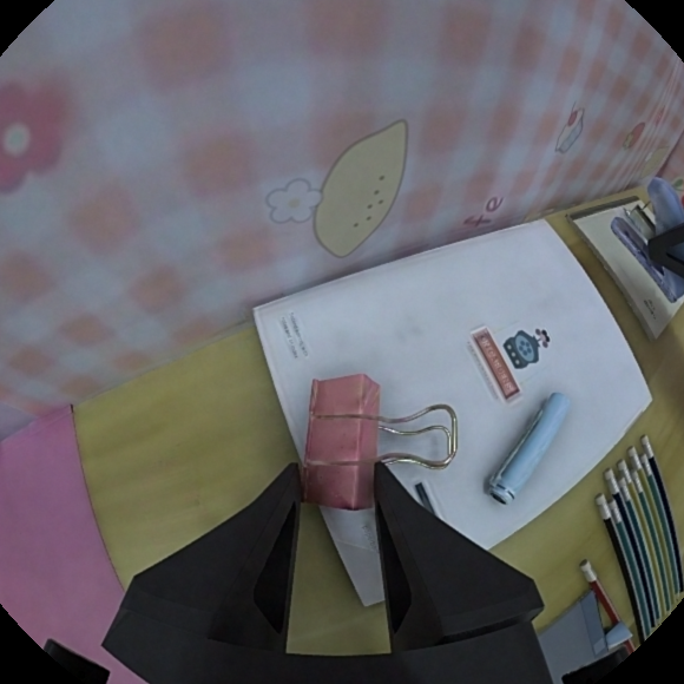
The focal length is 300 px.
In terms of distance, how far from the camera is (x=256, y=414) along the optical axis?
15.6cm

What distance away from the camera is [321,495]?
10.3cm

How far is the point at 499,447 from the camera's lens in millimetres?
134

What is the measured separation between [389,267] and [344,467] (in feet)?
0.392

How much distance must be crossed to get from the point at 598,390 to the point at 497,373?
8.1cm

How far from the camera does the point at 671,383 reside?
14.9 cm

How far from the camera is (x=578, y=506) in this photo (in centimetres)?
12.6

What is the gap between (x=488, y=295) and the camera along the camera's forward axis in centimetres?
16.8

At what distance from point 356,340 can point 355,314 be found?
15mm

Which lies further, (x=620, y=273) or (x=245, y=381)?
(x=620, y=273)

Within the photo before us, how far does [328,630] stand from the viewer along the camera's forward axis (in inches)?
4.19

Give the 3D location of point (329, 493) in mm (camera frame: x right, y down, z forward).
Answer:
(-4, 56, 102)

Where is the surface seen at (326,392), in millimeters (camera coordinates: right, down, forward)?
(-7, 21, 123)

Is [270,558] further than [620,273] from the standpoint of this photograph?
No

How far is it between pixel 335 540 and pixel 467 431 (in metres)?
0.084

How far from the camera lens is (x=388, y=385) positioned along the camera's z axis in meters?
0.149
